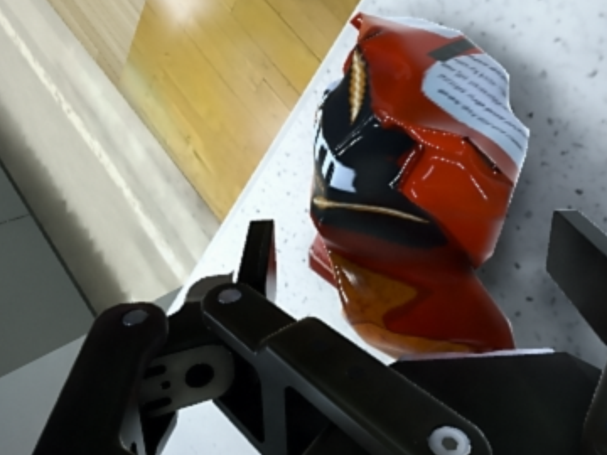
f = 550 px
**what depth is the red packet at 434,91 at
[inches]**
around 5.9 in

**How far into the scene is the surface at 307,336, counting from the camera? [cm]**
around 9.8 cm

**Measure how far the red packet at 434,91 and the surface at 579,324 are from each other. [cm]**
around 10.7 cm

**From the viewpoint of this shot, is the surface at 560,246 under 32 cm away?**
yes

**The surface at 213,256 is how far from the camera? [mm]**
around 340 mm

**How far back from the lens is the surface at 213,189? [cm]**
around 177.7 cm

